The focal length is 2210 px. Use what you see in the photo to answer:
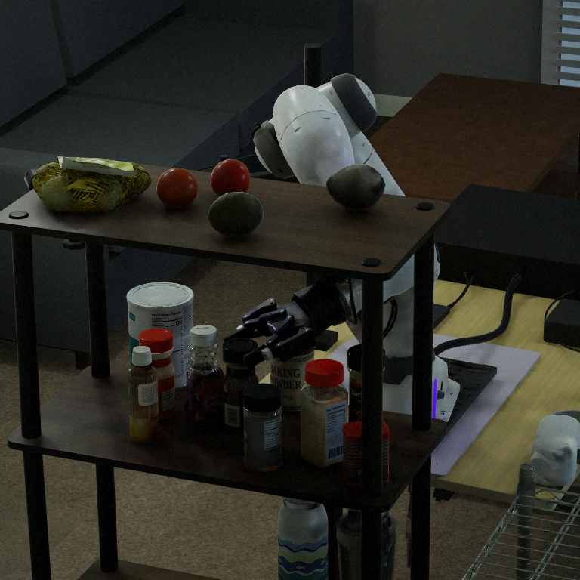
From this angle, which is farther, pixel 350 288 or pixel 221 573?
pixel 221 573

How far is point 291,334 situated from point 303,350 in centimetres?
4.2

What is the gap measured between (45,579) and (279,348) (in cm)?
52.7

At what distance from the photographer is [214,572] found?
16.316 ft

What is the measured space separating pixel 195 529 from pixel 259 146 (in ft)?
5.480

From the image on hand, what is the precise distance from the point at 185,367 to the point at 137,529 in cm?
179.9

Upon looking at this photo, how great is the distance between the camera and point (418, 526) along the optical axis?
10.984 ft

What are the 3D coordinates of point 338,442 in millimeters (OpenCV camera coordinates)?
(70, 220, 3176)

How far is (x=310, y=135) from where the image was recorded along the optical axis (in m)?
3.511

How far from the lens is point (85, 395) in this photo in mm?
3412

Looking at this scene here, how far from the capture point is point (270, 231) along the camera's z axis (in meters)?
3.080

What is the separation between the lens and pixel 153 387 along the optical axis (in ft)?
10.588

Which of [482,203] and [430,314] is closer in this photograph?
[430,314]

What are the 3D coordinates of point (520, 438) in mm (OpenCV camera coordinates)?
(424, 273, 4059)

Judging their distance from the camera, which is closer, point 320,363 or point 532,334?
point 320,363

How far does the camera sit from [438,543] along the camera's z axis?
199.25 inches

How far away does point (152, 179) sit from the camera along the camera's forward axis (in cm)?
328.5
